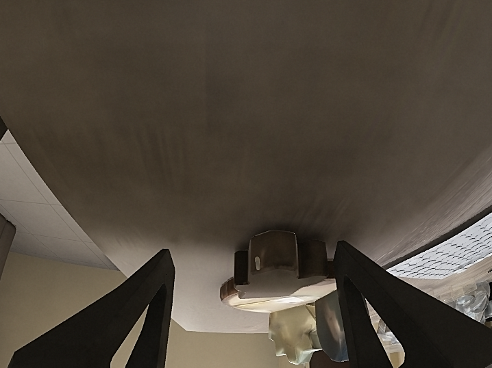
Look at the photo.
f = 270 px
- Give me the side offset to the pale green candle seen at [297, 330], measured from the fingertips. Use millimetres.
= 41 to the right
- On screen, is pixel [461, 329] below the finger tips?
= yes
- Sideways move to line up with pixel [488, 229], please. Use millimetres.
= 148 to the right
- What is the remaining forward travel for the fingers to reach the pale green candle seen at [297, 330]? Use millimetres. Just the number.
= 19
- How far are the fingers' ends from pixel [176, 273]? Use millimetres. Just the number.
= 70
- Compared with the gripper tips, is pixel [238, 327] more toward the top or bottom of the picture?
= bottom
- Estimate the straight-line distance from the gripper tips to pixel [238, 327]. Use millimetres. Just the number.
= 366
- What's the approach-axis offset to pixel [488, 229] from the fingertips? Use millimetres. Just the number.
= 6
